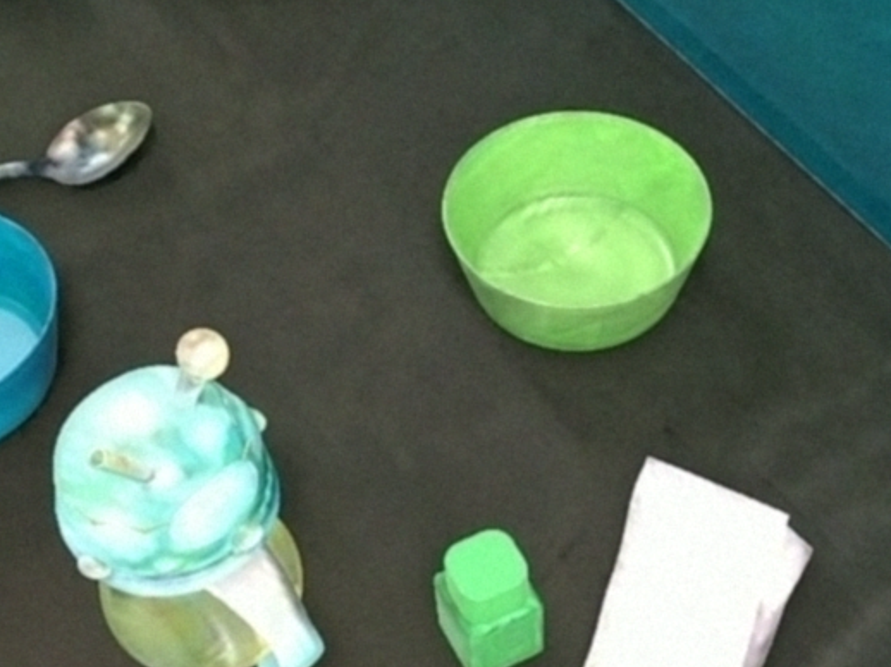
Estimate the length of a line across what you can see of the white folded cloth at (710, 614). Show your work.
Real size ≈ 6.8 cm
Opposite edges: (612, 573), (772, 640)
Apparent size = √((772 - 612)² + (640 - 573)²) = 173 px
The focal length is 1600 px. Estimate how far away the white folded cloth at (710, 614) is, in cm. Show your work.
Distance = focal length · real size / apparent size = 1600 · 6.8 / 173 = 62.9 cm
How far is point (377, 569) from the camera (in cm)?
64.4
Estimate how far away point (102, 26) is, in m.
0.822
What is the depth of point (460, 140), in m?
0.775
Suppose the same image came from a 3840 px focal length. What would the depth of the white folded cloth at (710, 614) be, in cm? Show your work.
Distance = focal length · real size / apparent size = 3840 · 6.8 / 173 = 150.9 cm
